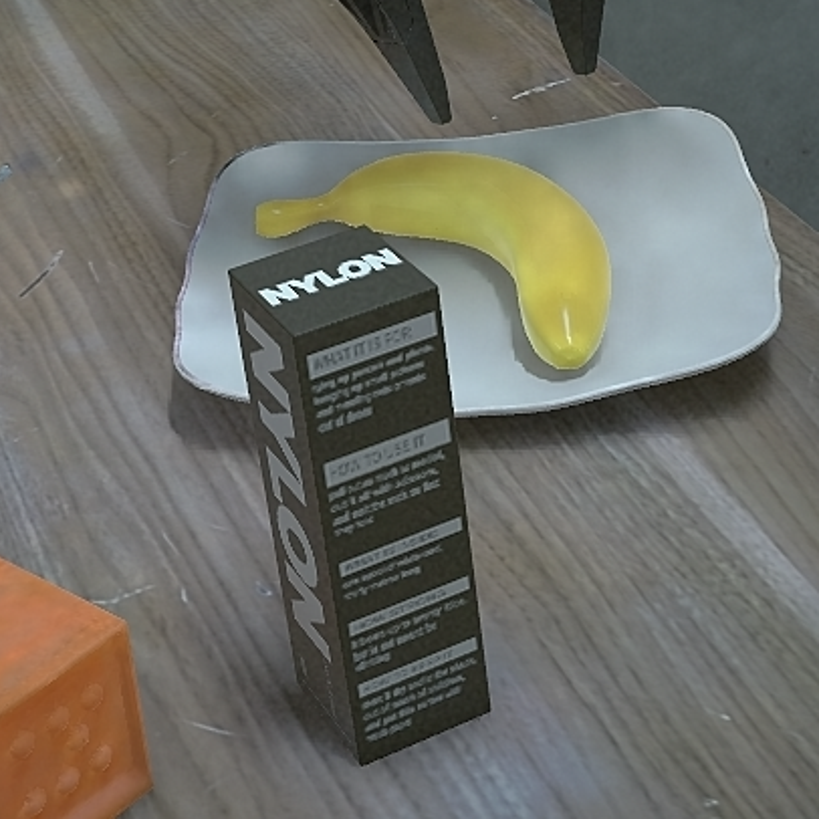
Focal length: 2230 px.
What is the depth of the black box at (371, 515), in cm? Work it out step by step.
Actual span ~ 13.9 cm
Edges: (326, 236), (410, 746)
Span in pixels = sqrt((410 - 326)**2 + (746 - 236)**2) = 517 px
Distance from the camera = focal length * actual span / span in pixels = 2230 * 13.9 / 517 = 60.0 cm
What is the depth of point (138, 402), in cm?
77.6
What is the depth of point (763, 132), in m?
1.674
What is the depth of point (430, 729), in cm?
60.0
